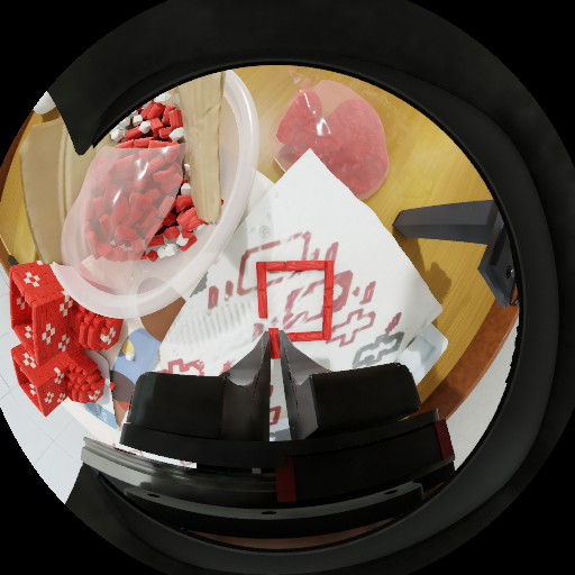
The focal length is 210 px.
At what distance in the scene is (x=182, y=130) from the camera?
114 millimetres

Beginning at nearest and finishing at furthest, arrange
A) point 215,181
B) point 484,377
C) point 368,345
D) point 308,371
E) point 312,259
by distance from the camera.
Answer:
point 308,371 < point 215,181 < point 312,259 < point 368,345 < point 484,377

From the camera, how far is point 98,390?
0.17 meters

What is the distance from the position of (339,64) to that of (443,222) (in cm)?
42.1

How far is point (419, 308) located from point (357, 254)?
0.288ft

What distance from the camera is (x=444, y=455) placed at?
22mm

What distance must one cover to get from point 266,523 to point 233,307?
0.17 meters

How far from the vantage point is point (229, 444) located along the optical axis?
25 millimetres

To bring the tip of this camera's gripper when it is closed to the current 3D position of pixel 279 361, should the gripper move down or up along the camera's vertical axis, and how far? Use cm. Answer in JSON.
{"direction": "down", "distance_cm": 4.1}

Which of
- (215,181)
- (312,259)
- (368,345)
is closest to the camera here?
(215,181)

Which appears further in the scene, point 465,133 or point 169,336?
point 169,336

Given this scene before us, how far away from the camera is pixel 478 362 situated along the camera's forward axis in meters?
0.54

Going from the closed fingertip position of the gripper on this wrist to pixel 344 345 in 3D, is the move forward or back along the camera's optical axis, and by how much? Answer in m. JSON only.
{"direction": "forward", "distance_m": 0.050}

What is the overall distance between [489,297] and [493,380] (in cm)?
107.3

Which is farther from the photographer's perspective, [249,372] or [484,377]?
[484,377]

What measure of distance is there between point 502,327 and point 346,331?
32.34 inches

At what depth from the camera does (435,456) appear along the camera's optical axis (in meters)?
0.02

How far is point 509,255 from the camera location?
16.0 cm

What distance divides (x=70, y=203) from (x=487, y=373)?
209.3cm

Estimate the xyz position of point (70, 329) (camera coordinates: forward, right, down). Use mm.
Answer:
(127, -208, 40)

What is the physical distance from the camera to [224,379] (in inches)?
1.36

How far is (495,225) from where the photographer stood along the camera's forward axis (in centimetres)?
17.0

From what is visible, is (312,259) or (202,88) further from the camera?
(312,259)

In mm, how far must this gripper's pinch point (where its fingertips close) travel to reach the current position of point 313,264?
59

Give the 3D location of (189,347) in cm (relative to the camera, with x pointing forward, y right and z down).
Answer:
(18.4, -9.4, 5.7)

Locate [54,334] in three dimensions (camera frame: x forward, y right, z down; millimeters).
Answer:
(106, -208, 42)

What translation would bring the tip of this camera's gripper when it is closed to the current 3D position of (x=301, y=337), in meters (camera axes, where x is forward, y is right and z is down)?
(0.037, 0.022, 0.015)
